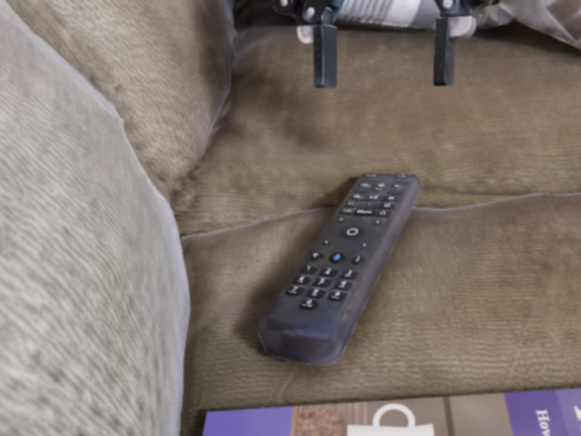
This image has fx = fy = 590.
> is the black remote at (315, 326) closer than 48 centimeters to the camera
yes
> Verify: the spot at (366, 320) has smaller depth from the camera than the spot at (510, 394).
no
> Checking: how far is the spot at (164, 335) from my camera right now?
28.3 centimeters
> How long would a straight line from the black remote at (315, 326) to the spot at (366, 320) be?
4.5 centimeters
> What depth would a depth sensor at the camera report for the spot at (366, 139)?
48.9 centimeters
